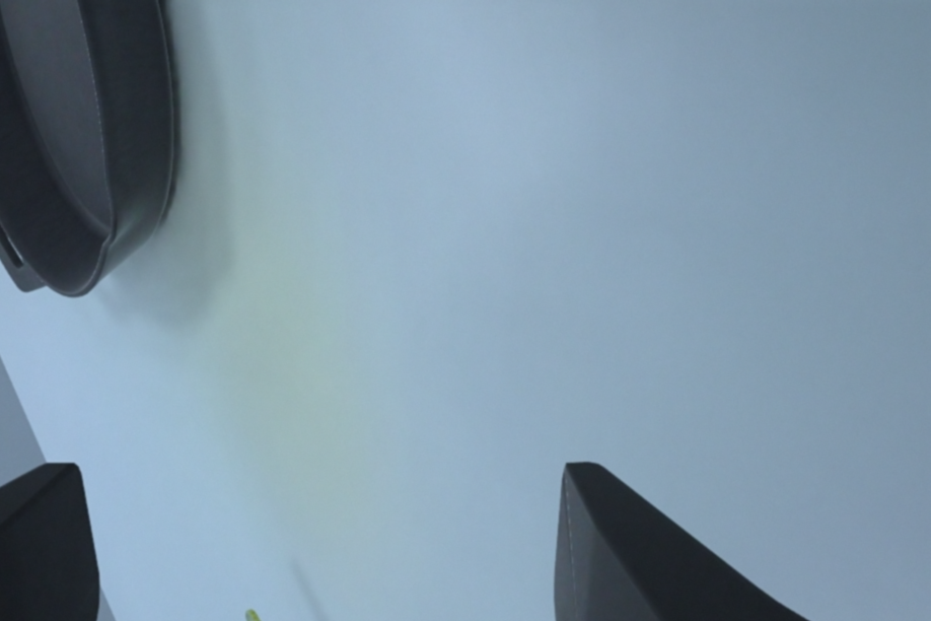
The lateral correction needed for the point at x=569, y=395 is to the right.
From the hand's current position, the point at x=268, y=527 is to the left.
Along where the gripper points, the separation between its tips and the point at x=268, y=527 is 31.0 cm.
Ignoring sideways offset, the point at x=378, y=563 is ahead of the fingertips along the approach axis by 24.2 cm.
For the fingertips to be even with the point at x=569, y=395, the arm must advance 16.9 cm.
